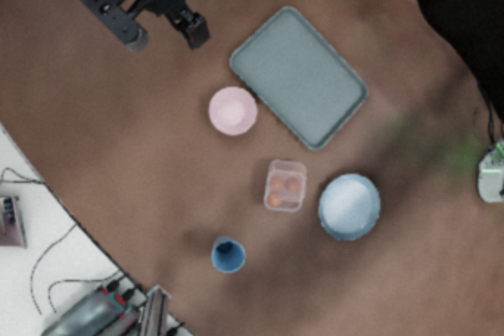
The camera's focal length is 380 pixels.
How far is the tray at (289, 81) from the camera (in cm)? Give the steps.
Actual span ≈ 34.5 cm
Edges: (256, 31), (344, 122)
Span in pixels = √((344 − 256)² + (122 − 31)²) = 127 px
Distance from the camera = focal length × actual span / span in pixels = 380 × 34.5 / 127 = 103.2 cm
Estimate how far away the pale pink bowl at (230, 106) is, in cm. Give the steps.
Actual span ≈ 12.1 cm
Edges: (232, 87), (232, 135)
Span in pixels = 135 − 87 = 48 px
Distance from the camera = focal length × actual span / span in pixels = 380 × 12.1 / 48 = 95.8 cm
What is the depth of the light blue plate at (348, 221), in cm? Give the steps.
Actual span ≈ 18.7 cm
Edges: (325, 230), (372, 183)
Span in pixels = √((372 − 325)² + (230 − 183)²) = 66 px
Distance from the camera = focal length × actual span / span in pixels = 380 × 18.7 / 66 = 107.7 cm
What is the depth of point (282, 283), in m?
0.989
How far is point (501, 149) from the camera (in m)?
1.071
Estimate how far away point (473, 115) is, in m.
1.154
